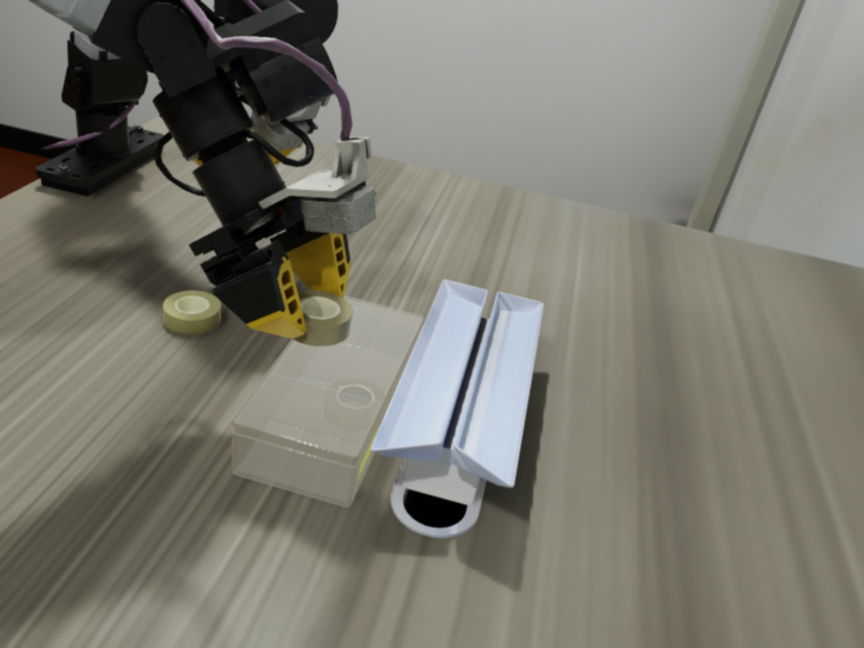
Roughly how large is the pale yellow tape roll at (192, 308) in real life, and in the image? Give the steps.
Real size ≈ 5.4 cm
Edge pixels: (163, 312), (220, 312)
Size in pixels = 220 − 163 = 57 px
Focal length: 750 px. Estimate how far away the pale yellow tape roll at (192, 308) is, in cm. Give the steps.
Depth = focal length × real size ÷ size in pixels = 750 × 5.4 ÷ 57 = 71.1 cm
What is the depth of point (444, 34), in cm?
224.3
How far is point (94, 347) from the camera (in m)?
0.687
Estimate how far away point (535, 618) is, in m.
0.516
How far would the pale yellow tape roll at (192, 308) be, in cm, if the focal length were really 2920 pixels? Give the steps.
Depth = focal length × real size ÷ size in pixels = 2920 × 5.4 ÷ 57 = 276.6 cm
